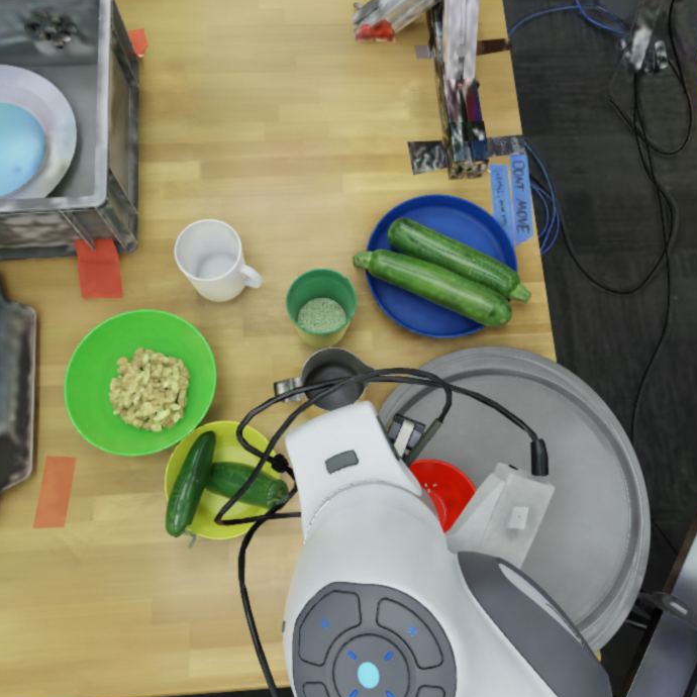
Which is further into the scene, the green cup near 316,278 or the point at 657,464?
the point at 657,464
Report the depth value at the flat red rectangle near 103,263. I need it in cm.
~77.7 cm
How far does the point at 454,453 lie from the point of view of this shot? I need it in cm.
~73.0 cm
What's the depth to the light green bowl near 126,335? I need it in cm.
~71.8 cm
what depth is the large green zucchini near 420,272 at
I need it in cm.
~73.0 cm
